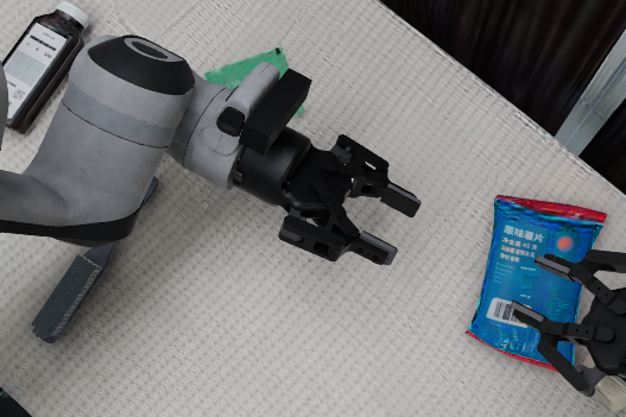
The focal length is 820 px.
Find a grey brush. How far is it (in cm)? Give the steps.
Position in the image: (78, 285)
Opposite edges: (61, 278), (88, 295)
Size in the image = sqrt((88 - 61)^2 + (295 - 278)^2) = 32 px
Real size ≈ 3.6 cm
Depth = focal length * real size / size in the image = 820 * 3.6 / 32 = 92.2 cm
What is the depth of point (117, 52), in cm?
66.4
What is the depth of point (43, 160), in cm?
67.3
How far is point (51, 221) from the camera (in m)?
0.636
